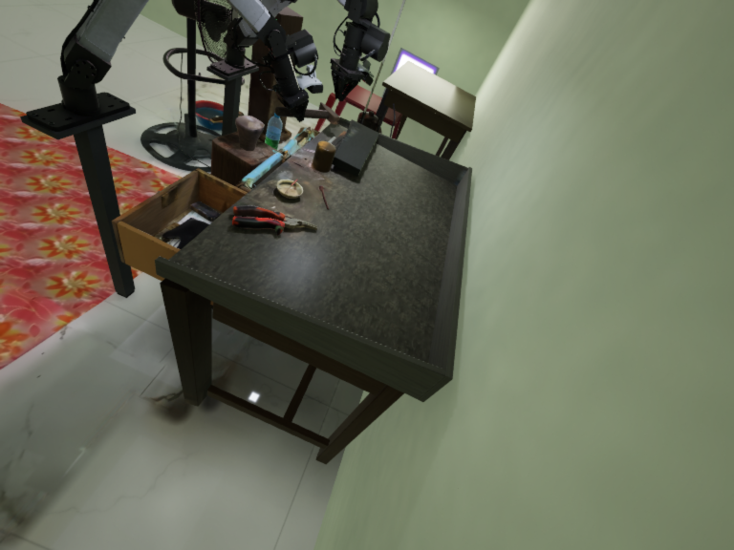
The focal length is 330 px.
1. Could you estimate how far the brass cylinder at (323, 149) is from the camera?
About 0.94 m.
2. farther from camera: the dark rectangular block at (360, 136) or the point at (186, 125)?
The point at (186, 125).
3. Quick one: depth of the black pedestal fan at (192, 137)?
About 1.86 m.
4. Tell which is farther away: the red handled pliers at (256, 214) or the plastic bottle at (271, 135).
The plastic bottle.
